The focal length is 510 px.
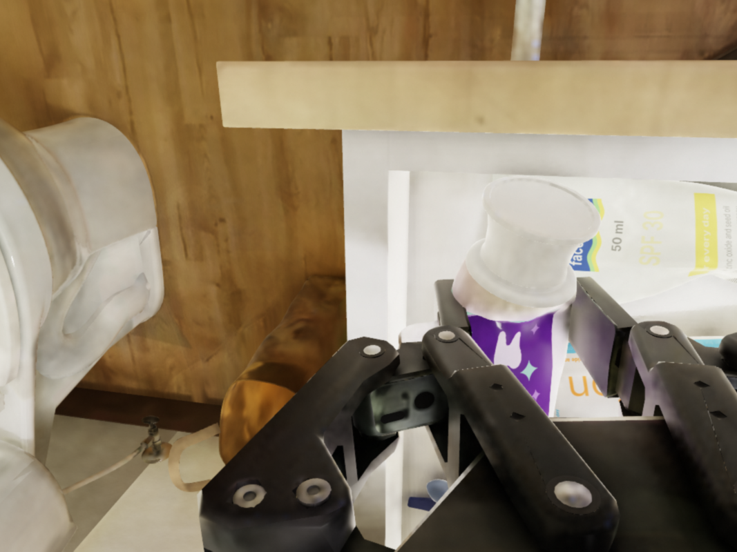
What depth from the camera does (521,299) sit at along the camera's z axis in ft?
0.436

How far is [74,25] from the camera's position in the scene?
0.970m

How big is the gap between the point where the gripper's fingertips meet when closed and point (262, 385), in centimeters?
75.6

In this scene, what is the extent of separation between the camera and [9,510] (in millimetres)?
720

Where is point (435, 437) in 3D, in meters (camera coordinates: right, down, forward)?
(0.016, 0.039, 0.121)

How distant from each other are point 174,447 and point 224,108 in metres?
0.683

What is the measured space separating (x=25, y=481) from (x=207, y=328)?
0.462 m

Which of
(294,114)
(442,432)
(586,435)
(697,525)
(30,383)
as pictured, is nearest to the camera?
(697,525)

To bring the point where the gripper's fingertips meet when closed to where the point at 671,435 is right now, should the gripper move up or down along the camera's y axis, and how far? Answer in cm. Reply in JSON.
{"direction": "down", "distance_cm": 2.0}

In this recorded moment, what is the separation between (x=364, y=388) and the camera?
0.108 m

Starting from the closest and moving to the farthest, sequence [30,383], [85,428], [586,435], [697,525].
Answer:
1. [697,525]
2. [586,435]
3. [30,383]
4. [85,428]

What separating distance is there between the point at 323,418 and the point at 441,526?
0.098 ft

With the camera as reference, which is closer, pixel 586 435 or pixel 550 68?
pixel 586 435

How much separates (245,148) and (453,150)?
88.4 cm

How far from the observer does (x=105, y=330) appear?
3.280 feet

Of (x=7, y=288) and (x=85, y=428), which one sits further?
(x=85, y=428)

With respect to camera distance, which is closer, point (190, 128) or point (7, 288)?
point (7, 288)

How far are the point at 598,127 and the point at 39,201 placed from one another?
32.64 inches

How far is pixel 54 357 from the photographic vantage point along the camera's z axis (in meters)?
0.886

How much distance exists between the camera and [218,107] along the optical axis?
0.967m

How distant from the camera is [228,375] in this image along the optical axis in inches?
47.20

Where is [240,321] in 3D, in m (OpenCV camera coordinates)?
(-0.284, 0.101, 1.135)

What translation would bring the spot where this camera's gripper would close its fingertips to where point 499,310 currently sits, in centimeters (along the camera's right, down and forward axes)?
(-1.2, 0.1, -3.2)

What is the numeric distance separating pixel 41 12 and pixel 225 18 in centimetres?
37.3

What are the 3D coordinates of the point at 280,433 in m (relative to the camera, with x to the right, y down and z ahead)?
(-0.016, 0.028, 0.091)

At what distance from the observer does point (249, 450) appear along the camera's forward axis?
0.087 metres

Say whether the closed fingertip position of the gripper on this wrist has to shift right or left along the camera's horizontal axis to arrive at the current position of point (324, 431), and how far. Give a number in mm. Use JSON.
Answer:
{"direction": "left", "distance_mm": 55}
